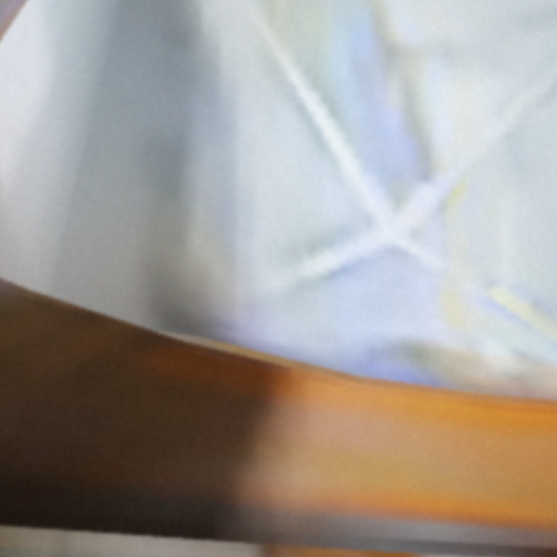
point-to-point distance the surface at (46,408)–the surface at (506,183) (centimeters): 6.5
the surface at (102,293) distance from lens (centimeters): 5.8
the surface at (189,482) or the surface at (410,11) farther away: surface at (410,11)
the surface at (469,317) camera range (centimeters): 7.1
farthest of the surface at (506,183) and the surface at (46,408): surface at (506,183)
